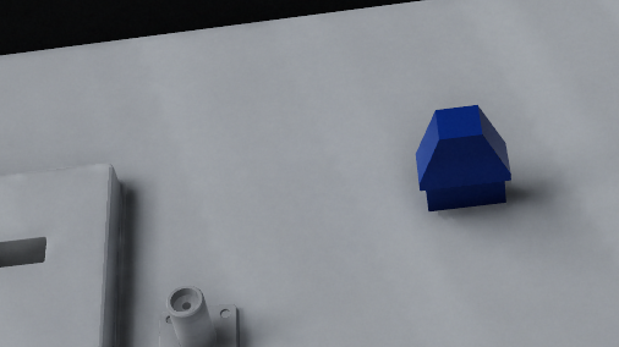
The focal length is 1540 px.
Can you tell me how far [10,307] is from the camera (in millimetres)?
346

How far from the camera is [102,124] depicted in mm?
390

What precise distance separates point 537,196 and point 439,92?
4.1cm

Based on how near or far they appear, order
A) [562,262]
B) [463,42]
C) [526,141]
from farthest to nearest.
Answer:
[463,42] → [526,141] → [562,262]

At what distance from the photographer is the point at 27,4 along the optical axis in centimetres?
43.4

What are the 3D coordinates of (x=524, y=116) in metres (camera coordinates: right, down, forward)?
(0.052, -0.014, 0.372)

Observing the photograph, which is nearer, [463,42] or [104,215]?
[104,215]

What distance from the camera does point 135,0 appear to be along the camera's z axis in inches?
16.86

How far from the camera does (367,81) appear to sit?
0.387 metres

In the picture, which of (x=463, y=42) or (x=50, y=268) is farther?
(x=463, y=42)

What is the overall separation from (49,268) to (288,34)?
0.308 feet

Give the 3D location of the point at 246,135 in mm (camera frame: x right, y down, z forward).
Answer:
(-16, -10, 381)

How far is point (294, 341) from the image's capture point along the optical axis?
0.339 metres

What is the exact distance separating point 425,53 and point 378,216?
0.176 ft

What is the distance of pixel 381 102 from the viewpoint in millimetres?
382

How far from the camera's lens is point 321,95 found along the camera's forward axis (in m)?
0.386

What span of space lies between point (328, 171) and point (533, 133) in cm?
5.0

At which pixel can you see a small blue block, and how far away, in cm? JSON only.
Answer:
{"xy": [456, 153], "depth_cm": 34.0}
